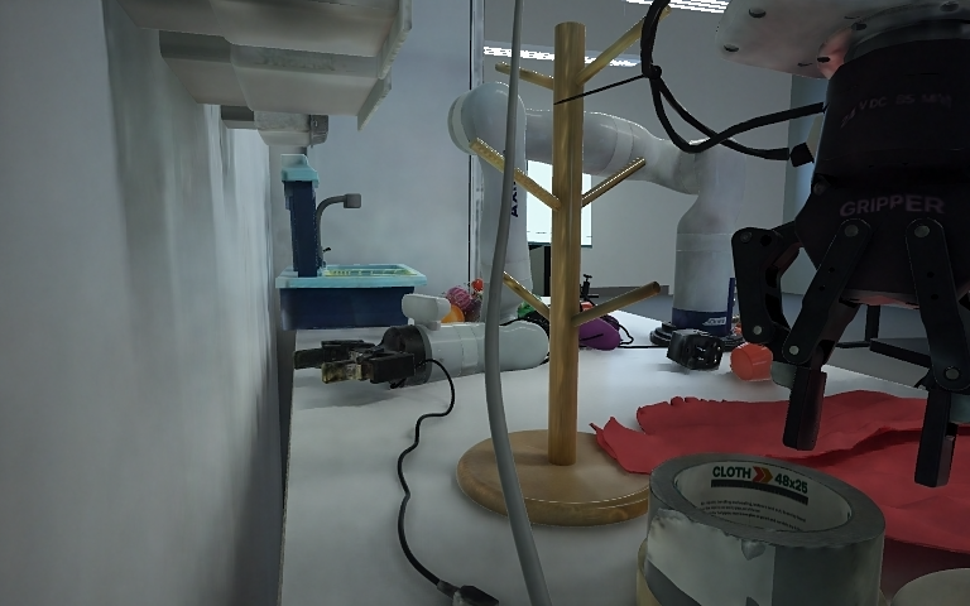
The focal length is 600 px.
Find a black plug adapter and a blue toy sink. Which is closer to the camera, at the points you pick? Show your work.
Black plug adapter: at (686, 349), depth ≈ 83.7 cm
Blue toy sink: at (383, 307), depth ≈ 119.9 cm
Comparison: 83.7 < 119.9
Closer: black plug adapter
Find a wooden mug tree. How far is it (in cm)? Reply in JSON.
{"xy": [558, 496], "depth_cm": 41.4}
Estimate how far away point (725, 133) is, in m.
0.33
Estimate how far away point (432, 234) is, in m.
1.70
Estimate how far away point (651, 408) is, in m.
0.62
